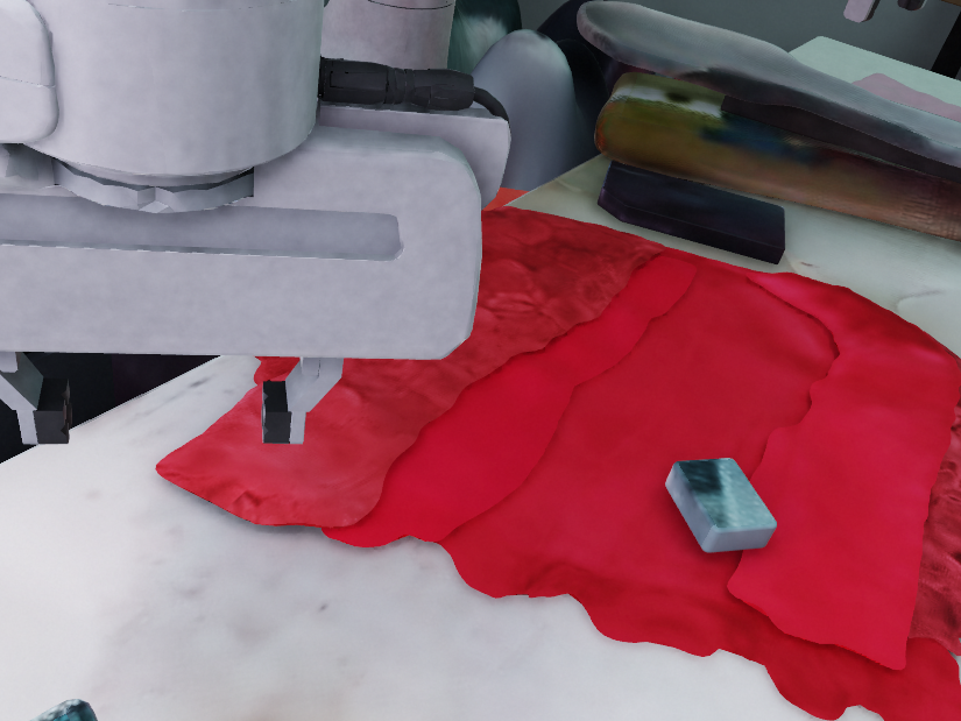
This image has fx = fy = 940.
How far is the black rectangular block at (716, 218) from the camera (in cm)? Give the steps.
Physical size ≈ 18.1 cm
Edges: (602, 187), (784, 237)
Apparent size = √((784 - 602)² + (237 - 187)²) = 189 px
Depth = focal length × physical size / apparent size = 940 × 18.1 / 189 = 90.0 cm
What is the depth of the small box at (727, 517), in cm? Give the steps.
Physical size ≈ 6.7 cm
Edges: (689, 460), (748, 549)
Apparent size = √((748 - 689)² + (549 - 460)²) = 107 px
Depth = focal length × physical size / apparent size = 940 × 6.7 / 107 = 58.9 cm
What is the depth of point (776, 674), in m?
0.526
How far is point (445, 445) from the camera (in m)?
0.621
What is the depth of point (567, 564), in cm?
56.3
